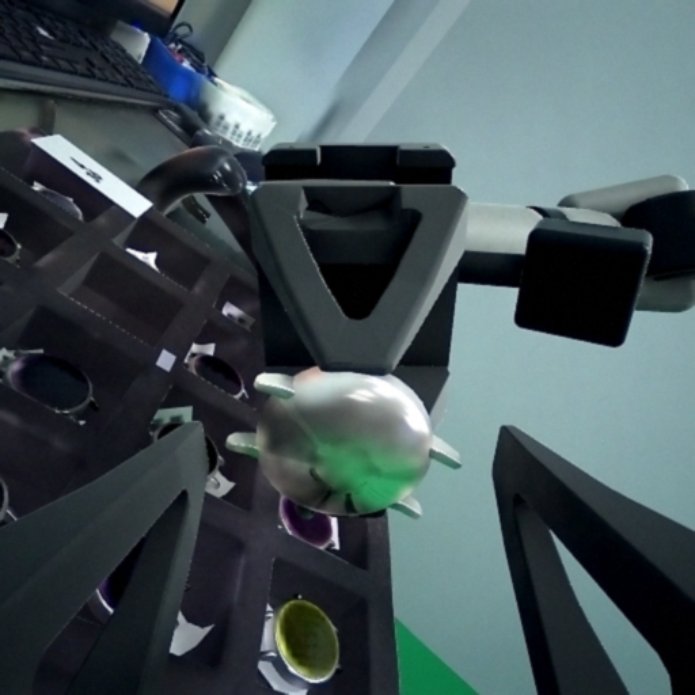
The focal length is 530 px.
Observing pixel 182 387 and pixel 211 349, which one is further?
pixel 211 349

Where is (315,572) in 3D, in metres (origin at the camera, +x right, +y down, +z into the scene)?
(-0.016, 0.112, 0.262)

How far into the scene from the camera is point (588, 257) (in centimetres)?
19.0

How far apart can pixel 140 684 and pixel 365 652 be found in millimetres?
193

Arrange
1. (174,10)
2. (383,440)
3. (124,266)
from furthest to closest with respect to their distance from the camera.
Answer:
1. (174,10)
2. (124,266)
3. (383,440)

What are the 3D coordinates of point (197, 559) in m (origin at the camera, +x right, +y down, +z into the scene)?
(-0.072, 0.102, 0.253)

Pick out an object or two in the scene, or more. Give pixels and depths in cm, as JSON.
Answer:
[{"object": "white card", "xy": [61, 149], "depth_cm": 37.7}, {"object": "black keyboard", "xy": [88, 53], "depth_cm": 61.2}]

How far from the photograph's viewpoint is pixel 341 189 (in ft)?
0.522

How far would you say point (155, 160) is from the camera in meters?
0.595

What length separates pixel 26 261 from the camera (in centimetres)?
32.5

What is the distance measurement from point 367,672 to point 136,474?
0.210 metres

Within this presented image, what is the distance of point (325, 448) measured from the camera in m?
0.111

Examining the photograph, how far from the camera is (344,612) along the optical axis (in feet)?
0.913

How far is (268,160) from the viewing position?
17.4cm

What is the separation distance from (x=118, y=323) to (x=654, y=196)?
430 mm

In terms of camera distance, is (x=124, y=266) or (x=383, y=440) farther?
(x=124, y=266)

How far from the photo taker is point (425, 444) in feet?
0.376

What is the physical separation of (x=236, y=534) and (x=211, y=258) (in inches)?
9.40
